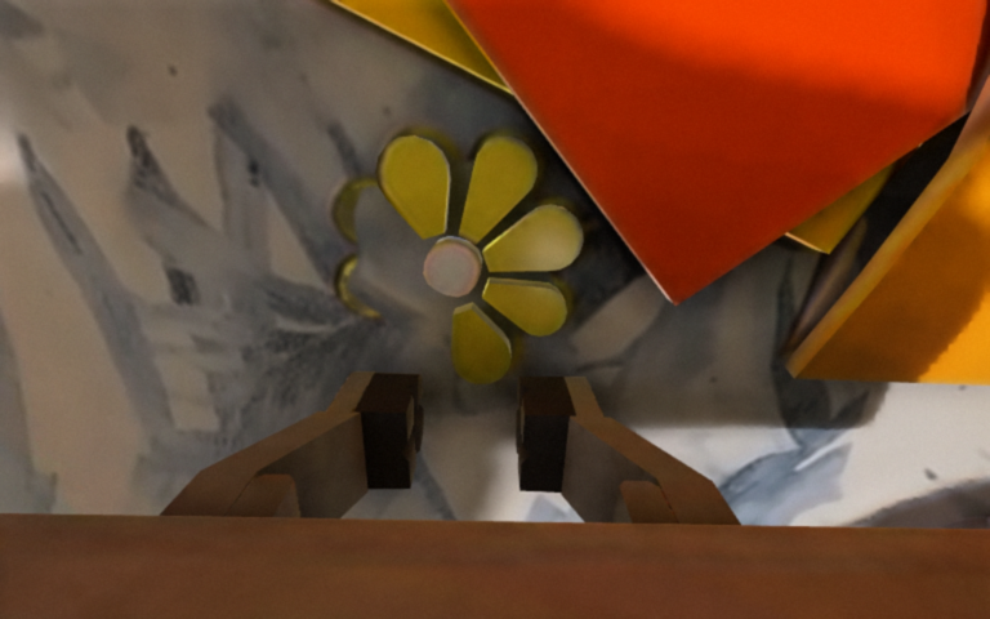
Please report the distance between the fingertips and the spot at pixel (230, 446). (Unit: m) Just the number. 0.066
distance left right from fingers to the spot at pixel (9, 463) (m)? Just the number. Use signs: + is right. -0.124
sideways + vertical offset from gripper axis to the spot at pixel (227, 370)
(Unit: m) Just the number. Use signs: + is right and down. (-0.059, -0.004)
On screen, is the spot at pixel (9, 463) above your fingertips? no
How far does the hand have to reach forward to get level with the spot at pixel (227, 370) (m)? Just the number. 0.006
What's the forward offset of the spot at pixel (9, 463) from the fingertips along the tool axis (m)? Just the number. 0.008
